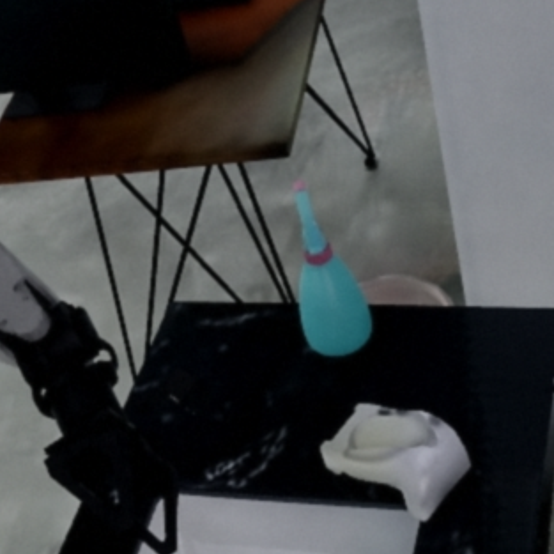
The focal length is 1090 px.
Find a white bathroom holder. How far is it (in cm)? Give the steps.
Location: (399, 468)
Edges: (346, 423), (454, 483)
Size in pixels = sqrt((454 - 346)^2 + (483 - 423)^2) = 124 px
True size: about 13.4 cm
Distance = focal length * true size / size in pixels = 1090 * 13.4 / 124 = 117.8 cm
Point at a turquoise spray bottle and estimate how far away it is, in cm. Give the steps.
Location: (337, 310)
Edges: (301, 313), (364, 298)
Size in pixels = sqrt((364 - 301)^2 + (313 - 298)^2) = 65 px
True size: about 7.6 cm
Distance = focal length * true size / size in pixels = 1090 * 7.6 / 65 = 127.4 cm
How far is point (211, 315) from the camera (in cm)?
140.0
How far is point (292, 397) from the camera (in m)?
1.273
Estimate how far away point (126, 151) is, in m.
1.932
